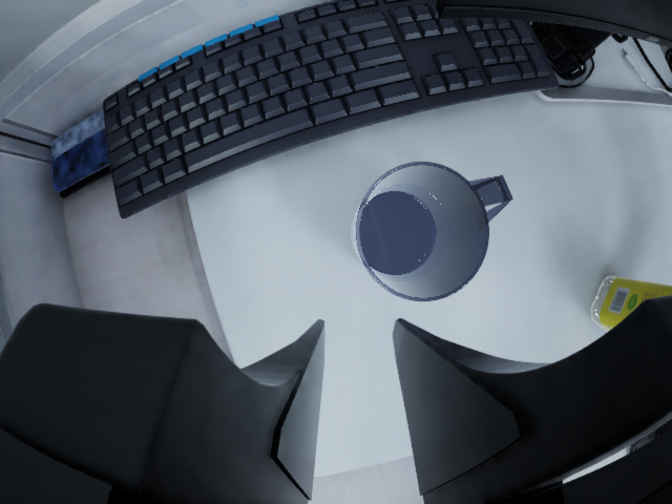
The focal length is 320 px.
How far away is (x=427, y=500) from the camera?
7.7 centimetres

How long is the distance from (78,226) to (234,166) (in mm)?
256

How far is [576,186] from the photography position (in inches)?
10.06

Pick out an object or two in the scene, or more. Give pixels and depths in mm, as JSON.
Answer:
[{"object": "black keyboard", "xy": [343, 53], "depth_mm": 230}]

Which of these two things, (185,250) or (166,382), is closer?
(166,382)

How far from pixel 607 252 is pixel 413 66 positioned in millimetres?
278

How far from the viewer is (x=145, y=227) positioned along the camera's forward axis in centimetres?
31.1

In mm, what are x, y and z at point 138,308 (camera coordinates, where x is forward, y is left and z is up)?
(315, 227, -64)

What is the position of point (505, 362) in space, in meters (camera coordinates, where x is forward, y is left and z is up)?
(0.061, -0.037, -0.024)

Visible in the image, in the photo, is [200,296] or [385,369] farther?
[200,296]

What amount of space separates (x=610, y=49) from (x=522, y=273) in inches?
13.36

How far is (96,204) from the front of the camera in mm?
310

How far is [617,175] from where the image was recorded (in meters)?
0.254

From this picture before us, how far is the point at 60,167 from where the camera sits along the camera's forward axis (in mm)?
277

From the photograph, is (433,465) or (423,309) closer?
(433,465)

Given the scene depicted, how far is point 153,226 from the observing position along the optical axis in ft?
1.020

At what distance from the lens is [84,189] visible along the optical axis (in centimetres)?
30.9

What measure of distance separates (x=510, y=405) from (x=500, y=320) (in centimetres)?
25.3
